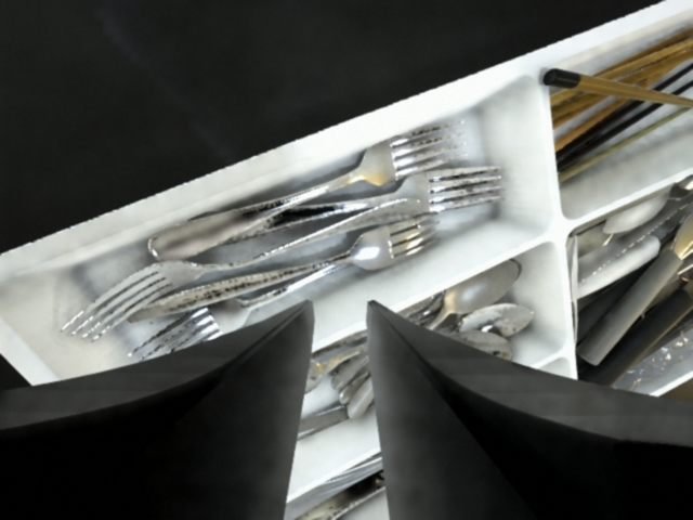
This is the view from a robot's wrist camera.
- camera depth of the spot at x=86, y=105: 13.7 centimeters
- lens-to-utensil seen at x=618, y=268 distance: 21.0 centimeters
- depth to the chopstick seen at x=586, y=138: 19.5 centimeters
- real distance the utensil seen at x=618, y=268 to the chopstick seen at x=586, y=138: 10.0 centimeters
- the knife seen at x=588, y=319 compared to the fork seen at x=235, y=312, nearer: The fork
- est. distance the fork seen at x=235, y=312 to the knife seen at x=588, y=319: 26.6 centimeters
